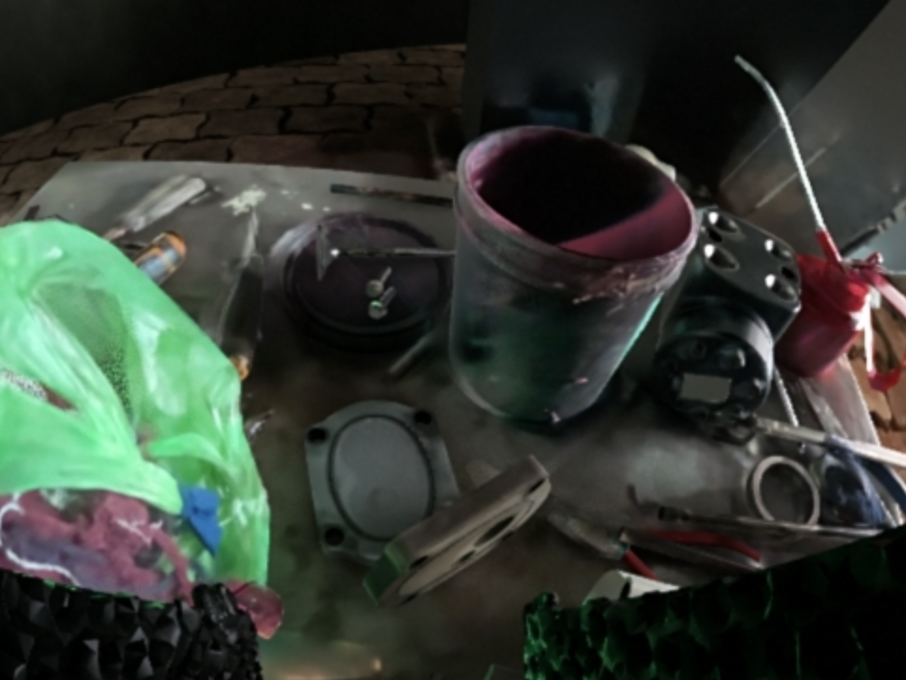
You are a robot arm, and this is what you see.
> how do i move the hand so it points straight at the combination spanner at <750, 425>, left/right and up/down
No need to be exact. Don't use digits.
Ten inches right; one inch up
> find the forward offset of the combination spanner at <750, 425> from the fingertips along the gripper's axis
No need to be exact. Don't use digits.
Ten inches
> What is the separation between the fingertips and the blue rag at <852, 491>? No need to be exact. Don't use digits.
Fifteen inches
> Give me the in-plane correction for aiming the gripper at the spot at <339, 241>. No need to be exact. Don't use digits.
One inch left; seven inches up
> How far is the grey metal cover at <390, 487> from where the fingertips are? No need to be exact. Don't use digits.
Nine inches
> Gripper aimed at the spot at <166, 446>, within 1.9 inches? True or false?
False
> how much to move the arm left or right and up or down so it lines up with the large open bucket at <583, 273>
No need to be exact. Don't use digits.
Three inches right; four inches up
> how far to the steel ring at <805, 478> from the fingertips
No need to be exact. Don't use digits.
Fifteen inches
